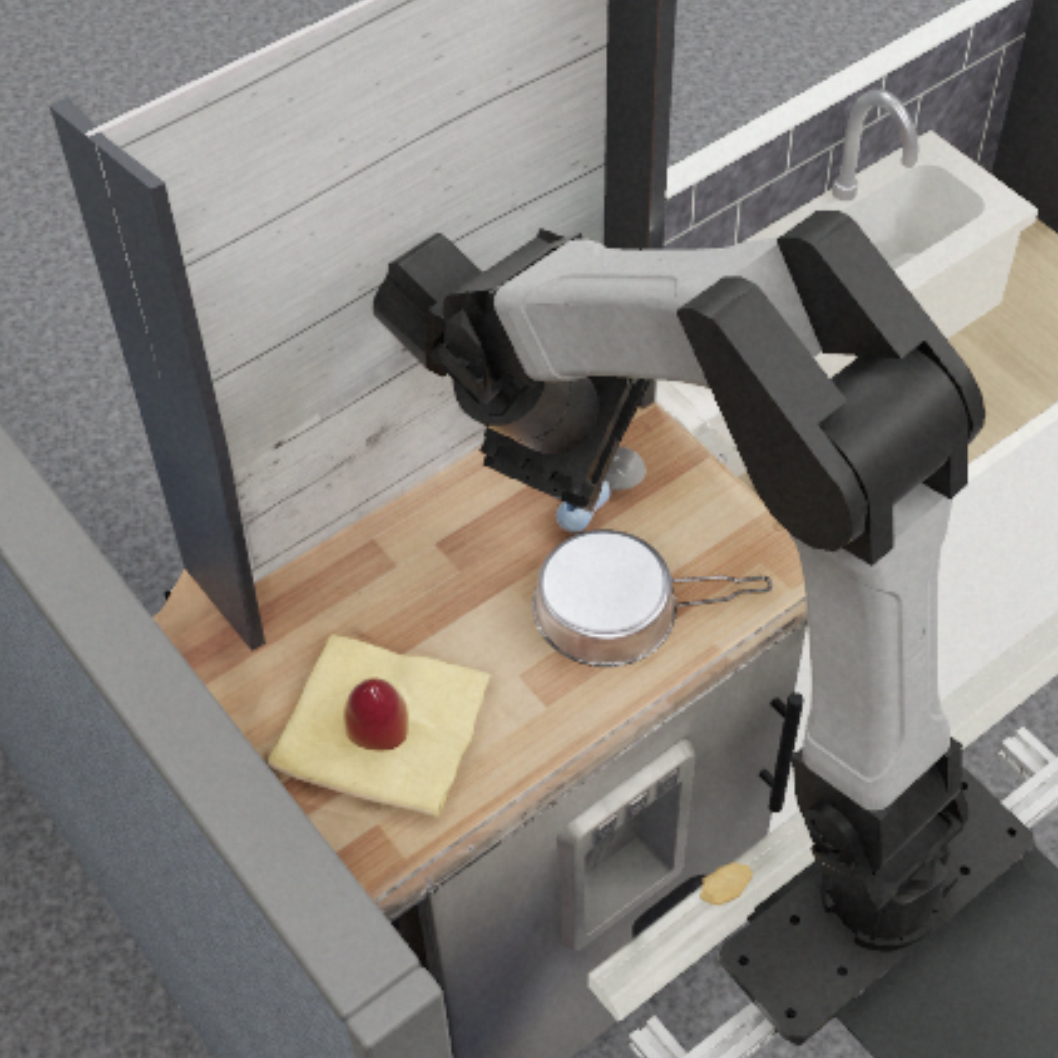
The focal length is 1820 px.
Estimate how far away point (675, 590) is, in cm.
123.6
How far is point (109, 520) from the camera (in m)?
2.021
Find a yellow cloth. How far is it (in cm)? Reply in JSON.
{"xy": [322, 700], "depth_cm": 117.3}
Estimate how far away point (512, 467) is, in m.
1.142
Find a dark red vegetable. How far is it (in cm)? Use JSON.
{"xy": [364, 718], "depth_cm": 113.0}
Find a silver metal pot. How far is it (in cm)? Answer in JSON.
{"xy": [595, 585], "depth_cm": 120.3}
